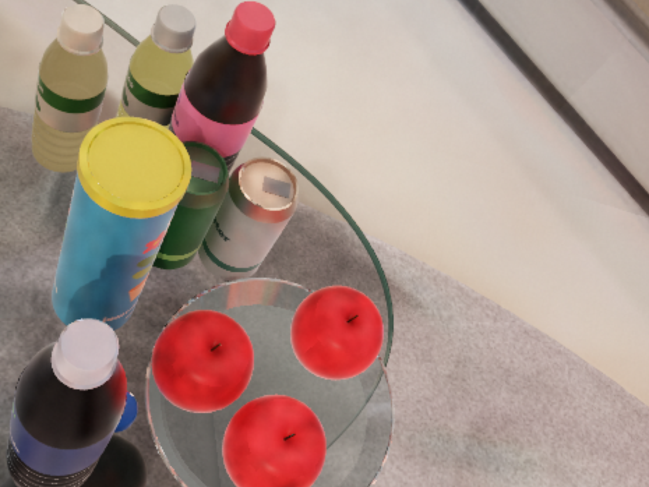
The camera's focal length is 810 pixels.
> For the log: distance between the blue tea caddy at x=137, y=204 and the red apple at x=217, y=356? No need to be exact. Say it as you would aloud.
Sixteen centimetres.
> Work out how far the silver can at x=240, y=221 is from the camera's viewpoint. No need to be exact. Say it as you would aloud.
Sixty-two centimetres.
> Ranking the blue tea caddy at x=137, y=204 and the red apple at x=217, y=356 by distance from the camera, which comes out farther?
The red apple.
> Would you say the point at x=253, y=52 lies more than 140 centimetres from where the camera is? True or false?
False.
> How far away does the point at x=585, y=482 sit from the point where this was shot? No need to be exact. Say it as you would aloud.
One hundred twenty-one centimetres.
